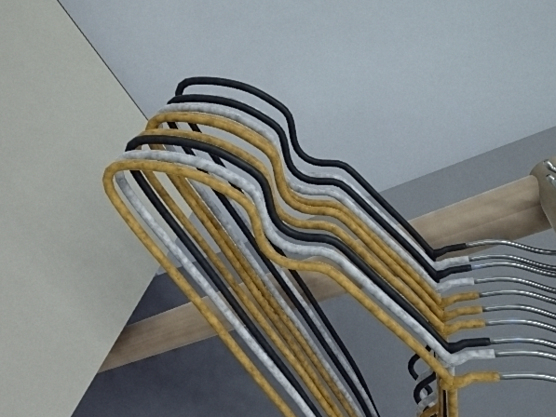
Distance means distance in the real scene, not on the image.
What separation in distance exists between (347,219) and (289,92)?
0.252 meters

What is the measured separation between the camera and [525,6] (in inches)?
13.85

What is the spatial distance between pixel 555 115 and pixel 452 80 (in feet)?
0.327

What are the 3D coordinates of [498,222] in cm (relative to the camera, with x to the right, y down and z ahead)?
(12.6, 0.9, 24.4)

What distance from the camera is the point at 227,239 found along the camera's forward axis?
231 millimetres

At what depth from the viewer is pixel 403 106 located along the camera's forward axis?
413 millimetres

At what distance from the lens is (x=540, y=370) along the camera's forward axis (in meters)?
0.379

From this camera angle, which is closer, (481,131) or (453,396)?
(453,396)

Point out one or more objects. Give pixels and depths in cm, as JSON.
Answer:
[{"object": "black hanger", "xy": [467, 268], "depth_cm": 22.7}, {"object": "mustard-yellow hanger", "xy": [413, 285], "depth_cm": 20.8}, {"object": "white hanger", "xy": [391, 306], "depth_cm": 18.5}]

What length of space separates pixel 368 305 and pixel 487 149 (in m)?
0.312

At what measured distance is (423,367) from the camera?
0.426 m

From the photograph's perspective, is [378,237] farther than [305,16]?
No

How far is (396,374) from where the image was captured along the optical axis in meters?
0.438

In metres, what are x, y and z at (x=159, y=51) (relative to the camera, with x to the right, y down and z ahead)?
(-0.113, -0.150, 0.427)

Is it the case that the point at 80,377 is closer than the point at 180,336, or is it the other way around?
the point at 80,377

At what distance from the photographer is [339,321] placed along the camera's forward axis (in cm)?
47.2

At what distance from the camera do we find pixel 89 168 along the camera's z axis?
0.373m

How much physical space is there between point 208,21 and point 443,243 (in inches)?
11.40
